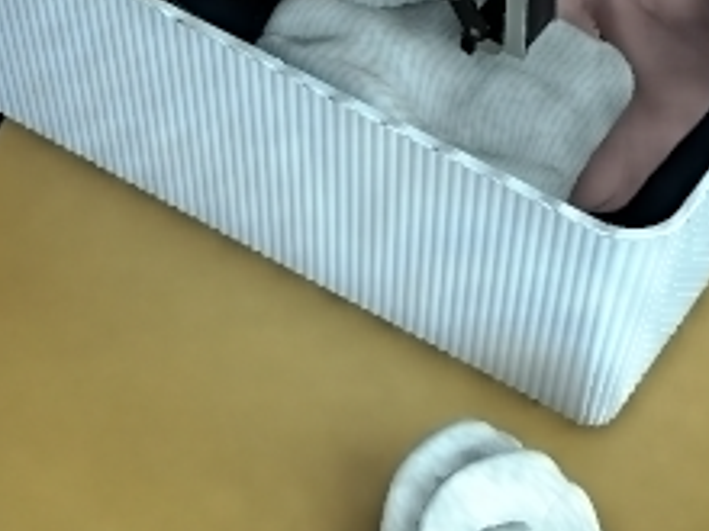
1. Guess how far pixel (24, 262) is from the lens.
roughly 109.6 cm
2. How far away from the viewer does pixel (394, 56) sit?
roughly 101.8 cm
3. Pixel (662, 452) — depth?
roughly 103.6 cm
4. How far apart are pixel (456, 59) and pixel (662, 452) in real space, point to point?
roughly 20.4 cm
